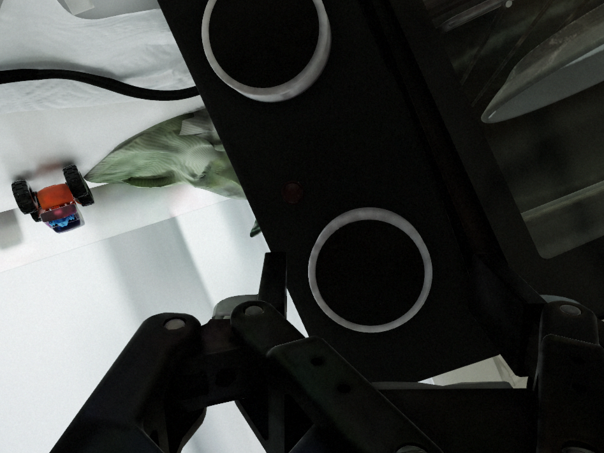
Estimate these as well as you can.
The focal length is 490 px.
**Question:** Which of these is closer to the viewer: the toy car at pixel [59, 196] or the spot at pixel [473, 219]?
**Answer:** The spot at pixel [473, 219] is nearer.

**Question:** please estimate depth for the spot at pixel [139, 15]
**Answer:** It's about 21.7 centimetres away.

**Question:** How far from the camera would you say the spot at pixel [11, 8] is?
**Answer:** Somewhere near 19.9 centimetres.

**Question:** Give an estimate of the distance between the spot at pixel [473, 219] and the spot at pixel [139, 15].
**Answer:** 16.8 centimetres or so.

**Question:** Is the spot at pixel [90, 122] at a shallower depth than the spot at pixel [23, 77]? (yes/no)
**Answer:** No.

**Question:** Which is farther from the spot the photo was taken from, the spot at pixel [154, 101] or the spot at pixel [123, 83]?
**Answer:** That would be the spot at pixel [154, 101].

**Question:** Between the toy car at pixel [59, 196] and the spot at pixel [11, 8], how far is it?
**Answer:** I get 21.7 centimetres.

